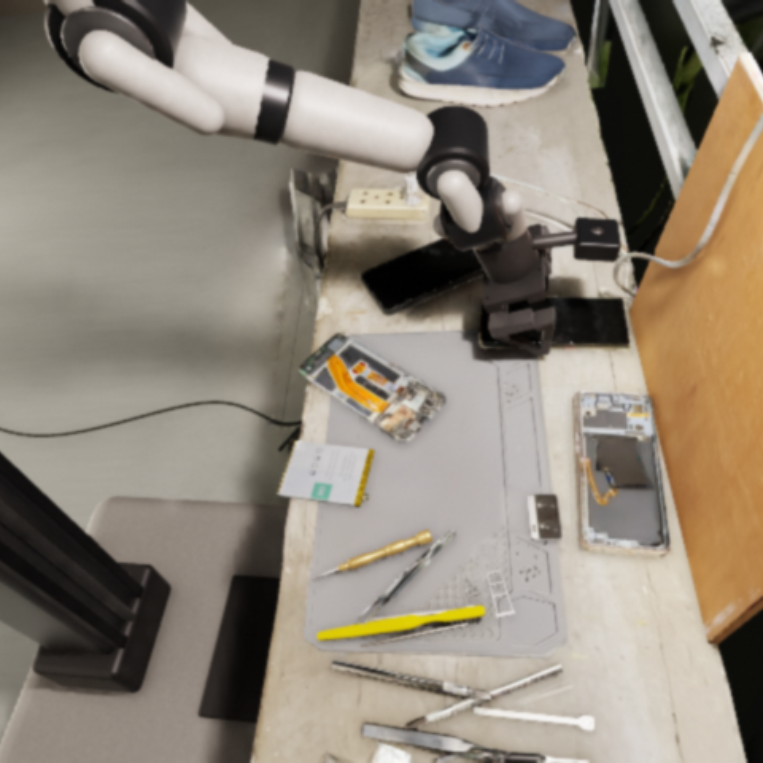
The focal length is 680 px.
Say how far the black phone at (437, 267) is from the grey repair mat at (491, 401). Use mm.
212 millimetres
How far does the camera sit from the black phone at (437, 267) (mm)?
861 millimetres
The blue sneaker at (428, 62) is how far from the camera (mm)?
1120 millimetres
What would a ruler say the blue sneaker at (428, 62) is, lengthwise (mm)?
264 millimetres
